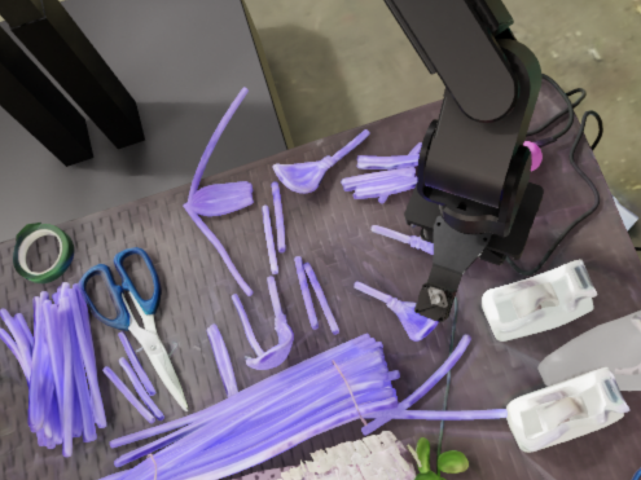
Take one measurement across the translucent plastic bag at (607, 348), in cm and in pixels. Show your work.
Physical size ~ 6.4 cm
Edge pixels: (599, 324), (623, 390)
Size in the image = sqrt((623 - 599)**2 + (390 - 324)**2) = 70 px
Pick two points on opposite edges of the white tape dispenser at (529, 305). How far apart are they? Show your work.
Physical size ~ 9.9 cm
Edge pixels: (488, 320), (592, 284)
Size in the image = sqrt((592 - 488)**2 + (320 - 284)**2) = 110 px
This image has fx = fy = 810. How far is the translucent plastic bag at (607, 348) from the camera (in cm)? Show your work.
Depth = focal length * physical size / size in the image = 810 * 6.4 / 70 = 74.1 cm
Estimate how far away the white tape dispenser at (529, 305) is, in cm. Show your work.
Depth = focal length * physical size / size in the image = 810 * 9.9 / 110 = 72.9 cm
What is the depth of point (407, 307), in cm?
77.6
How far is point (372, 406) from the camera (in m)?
0.731
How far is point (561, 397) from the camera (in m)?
0.706
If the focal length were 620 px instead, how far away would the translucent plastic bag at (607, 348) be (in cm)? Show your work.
Depth = focal length * physical size / size in the image = 620 * 6.4 / 70 = 56.7 cm
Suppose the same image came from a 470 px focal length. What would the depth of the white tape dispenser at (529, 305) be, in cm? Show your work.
Depth = focal length * physical size / size in the image = 470 * 9.9 / 110 = 42.3 cm
